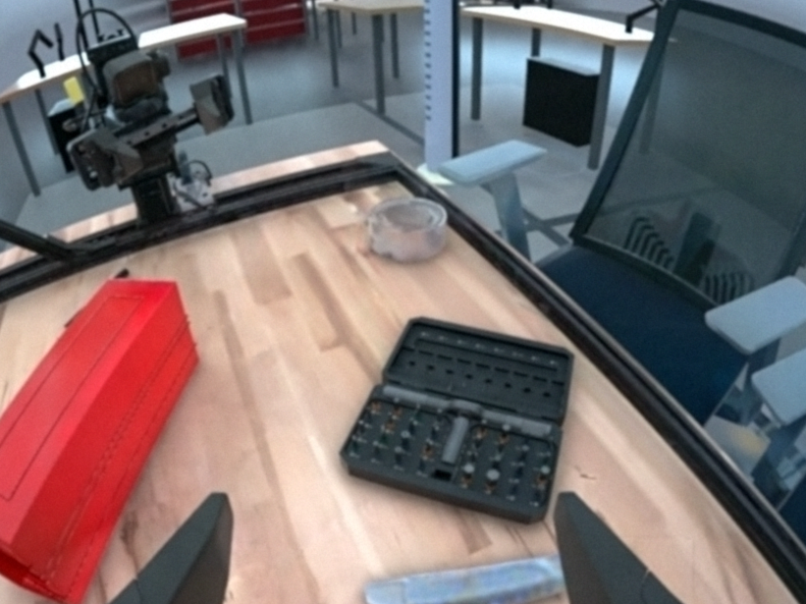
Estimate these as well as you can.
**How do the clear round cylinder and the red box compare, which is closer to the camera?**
red box

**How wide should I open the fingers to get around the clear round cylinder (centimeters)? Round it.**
9

